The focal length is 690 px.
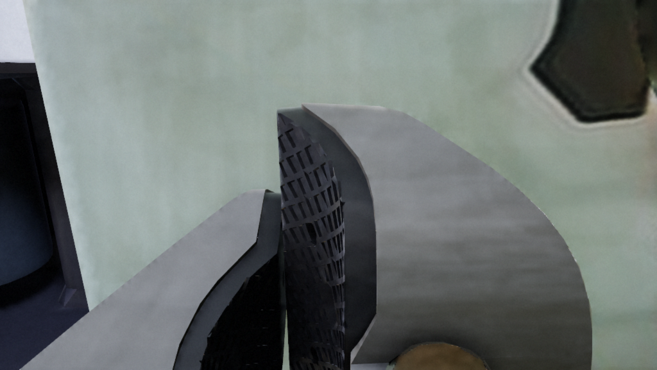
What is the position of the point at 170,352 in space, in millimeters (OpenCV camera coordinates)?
(-15, 16, 66)

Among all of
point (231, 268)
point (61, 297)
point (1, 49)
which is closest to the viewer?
point (231, 268)

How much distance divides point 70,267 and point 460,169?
2.411 feet

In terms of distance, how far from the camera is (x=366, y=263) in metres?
0.054

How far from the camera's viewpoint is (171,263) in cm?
7.6

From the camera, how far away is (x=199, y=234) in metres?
0.081

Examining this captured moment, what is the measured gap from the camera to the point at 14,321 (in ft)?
2.359

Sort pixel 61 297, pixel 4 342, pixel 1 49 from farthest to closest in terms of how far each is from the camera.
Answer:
pixel 61 297
pixel 4 342
pixel 1 49

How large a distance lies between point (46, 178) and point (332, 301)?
696mm

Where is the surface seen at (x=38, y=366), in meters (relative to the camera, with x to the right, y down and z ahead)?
(-0.027, 0.017, 0.065)

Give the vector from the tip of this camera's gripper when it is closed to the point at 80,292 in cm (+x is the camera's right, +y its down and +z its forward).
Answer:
(-26.0, 11.2, 63.4)

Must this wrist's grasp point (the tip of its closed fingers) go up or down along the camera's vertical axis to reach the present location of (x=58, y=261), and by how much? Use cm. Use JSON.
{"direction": "down", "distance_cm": 9.0}

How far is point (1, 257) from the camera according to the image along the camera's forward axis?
27.90 inches

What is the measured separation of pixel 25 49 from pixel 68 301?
299 millimetres

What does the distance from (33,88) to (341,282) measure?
0.684m

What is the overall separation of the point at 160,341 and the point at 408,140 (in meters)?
0.031

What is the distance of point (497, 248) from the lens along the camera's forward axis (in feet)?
0.178

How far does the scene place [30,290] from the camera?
2.595ft

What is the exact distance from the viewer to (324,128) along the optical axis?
65 mm

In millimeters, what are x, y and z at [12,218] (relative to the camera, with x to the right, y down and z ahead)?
(-327, 35, 712)

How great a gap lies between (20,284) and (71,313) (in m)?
0.125

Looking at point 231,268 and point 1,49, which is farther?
point 1,49

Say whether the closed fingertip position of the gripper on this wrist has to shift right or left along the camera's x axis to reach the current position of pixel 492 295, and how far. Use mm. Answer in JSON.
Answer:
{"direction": "right", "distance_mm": 18}

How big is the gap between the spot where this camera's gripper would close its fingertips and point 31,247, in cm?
71.0

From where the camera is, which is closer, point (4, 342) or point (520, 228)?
point (520, 228)

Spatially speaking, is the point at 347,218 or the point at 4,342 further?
the point at 4,342

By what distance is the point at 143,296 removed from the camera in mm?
72
